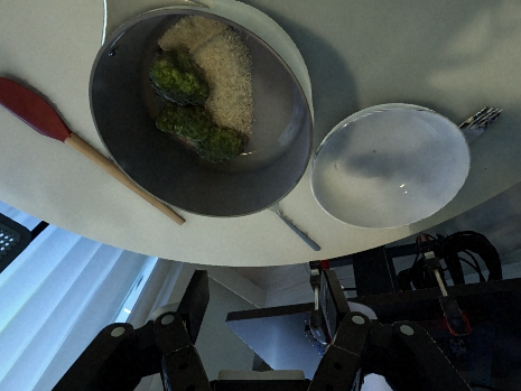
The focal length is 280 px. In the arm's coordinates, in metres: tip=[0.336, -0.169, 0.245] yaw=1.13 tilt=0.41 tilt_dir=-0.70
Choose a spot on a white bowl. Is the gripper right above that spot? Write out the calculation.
White bowl: at (402, 186)
Going straight down, the gripper lands at: (287, 120)
Gap right in the image ≈ 0.163 m
Gap up in the image ≈ -0.093 m
Image right, in the arm's axes = (cos(yaw), sin(yaw)) = (cos(1.13), sin(1.13)) = (0.427, 0.904)
Image up, in the arm's axes = (-sin(yaw), cos(yaw)) = (-0.904, 0.427)
Move = gap right × image right + gap up × image up = 0.163 × (0.427, 0.904) + (-0.093) × (-0.904, 0.427) = (0.154, 0.108) m
New position = tip + move = (0.336, -0.169) + (0.154, 0.108) = (0.490, -0.061) m
Distance to move = √(0.154² + 0.108²) = 0.188 m
Lined up (within 0.02 m)? 0.188 ≥ 0.02, so no
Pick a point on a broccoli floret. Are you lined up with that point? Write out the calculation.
Broccoli floret: at (211, 148)
Going straight down, the gripper lands at: (287, 120)
Gap right in the image ≈ -0.090 m
Gap up in the image ≈ -0.028 m
Image right, in the arm's axes = (cos(yaw), sin(yaw)) = (cos(1.13), sin(1.13)) = (0.427, 0.904)
Image up, in the arm's axes = (-sin(yaw), cos(yaw)) = (-0.904, 0.427)
Move = gap right × image right + gap up × image up = -0.090 × (0.427, 0.904) + (-0.028) × (-0.904, 0.427) = (-0.013, -0.093) m
New position = tip + move = (0.336, -0.169) + (-0.013, -0.093) = (0.323, -0.262) m
Distance to move = √((-0.013)² + (-0.093)²) = 0.094 m
Lined up (within 0.02 m)? 0.094 ≥ 0.02, so no
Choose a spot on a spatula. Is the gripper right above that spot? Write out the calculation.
Spatula: at (15, 100)
Going straight down, the gripper lands at: (287, 120)
Gap right in the image ≈ -0.361 m
Gap up in the image ≈ 0.006 m
Image right, in the arm's axes = (cos(yaw), sin(yaw)) = (cos(1.13), sin(1.13)) = (0.427, 0.904)
Image up, in the arm's axes = (-sin(yaw), cos(yaw)) = (-0.904, 0.427)
Move = gap right × image right + gap up × image up = -0.361 × (0.427, 0.904) + 0.006 × (-0.904, 0.427) = (-0.160, -0.324) m
New position = tip + move = (0.336, -0.169) + (-0.160, -0.324) = (0.176, -0.493) m
Distance to move = √((-0.160)² + (-0.324)²) = 0.361 m
Lined up (within 0.02 m)? 0.361 ≥ 0.02, so no
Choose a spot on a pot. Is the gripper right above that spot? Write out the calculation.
Pot: at (176, 183)
Going straight down, the gripper lands at: (287, 120)
Gap right in the image ≈ -0.126 m
Gap up in the image ≈ -0.055 m
Image right, in the arm's axes = (cos(yaw), sin(yaw)) = (cos(1.13), sin(1.13)) = (0.427, 0.904)
Image up, in the arm's axes = (-sin(yaw), cos(yaw)) = (-0.904, 0.427)
Move = gap right × image right + gap up × image up = -0.126 × (0.427, 0.904) + (-0.055) × (-0.904, 0.427) = (-0.004, -0.137) m
New position = tip + move = (0.336, -0.169) + (-0.004, -0.137) = (0.332, -0.306) m
Distance to move = √((-0.004)² + (-0.137)²) = 0.137 m
Lined up (within 0.02 m)? 0.137 ≥ 0.02, so no
